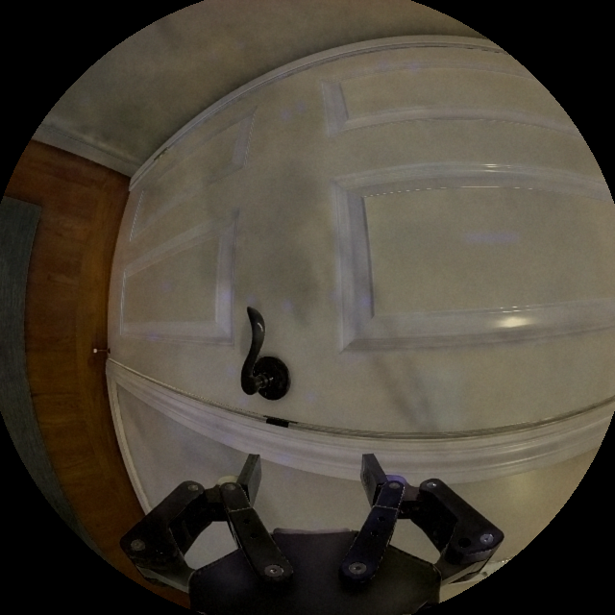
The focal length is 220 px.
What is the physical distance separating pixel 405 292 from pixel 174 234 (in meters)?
0.520

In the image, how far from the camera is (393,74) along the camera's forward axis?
0.256m

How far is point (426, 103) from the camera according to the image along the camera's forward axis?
23.2cm

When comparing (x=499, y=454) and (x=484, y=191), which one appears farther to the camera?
(x=484, y=191)

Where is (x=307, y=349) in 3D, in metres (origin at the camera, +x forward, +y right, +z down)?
(0.291, 0.001, 0.055)

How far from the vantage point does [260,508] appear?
0.303 meters

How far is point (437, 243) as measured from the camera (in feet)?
0.755

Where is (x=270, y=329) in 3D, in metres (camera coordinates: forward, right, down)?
(0.318, -0.053, 0.031)

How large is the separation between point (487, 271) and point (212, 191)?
51.6 centimetres

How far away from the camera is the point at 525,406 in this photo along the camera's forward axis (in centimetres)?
16.1

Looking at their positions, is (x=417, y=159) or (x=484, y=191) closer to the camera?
(x=484, y=191)

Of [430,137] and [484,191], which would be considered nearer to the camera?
[484,191]

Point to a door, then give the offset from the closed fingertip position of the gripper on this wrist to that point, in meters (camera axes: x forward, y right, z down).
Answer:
[468, 210], offset (0.082, 0.201, -0.231)

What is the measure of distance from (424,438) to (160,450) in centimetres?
66.4

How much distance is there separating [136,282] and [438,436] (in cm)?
80.5

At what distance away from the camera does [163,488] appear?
0.467 meters

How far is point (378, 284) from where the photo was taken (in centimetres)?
25.9

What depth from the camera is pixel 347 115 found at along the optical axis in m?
0.295
